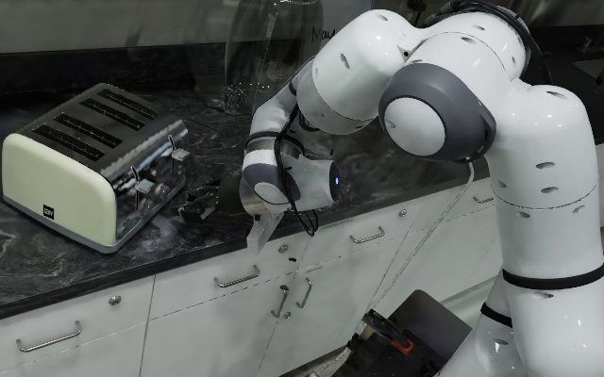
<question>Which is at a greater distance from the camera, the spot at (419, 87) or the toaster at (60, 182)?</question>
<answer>The more distant is the toaster at (60, 182).</answer>
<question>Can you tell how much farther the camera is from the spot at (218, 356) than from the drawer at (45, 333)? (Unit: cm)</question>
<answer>45.1cm, approximately.</answer>
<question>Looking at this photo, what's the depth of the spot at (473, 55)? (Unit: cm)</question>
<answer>About 55.9cm.</answer>
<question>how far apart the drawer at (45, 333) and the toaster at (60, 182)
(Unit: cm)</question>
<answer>I'd say 28.6cm.</answer>
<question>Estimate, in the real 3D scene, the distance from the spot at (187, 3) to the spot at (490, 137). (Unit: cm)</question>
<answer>Around 108.7cm, point to point.</answer>
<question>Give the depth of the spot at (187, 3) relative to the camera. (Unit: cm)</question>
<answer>143.0cm or so.</answer>
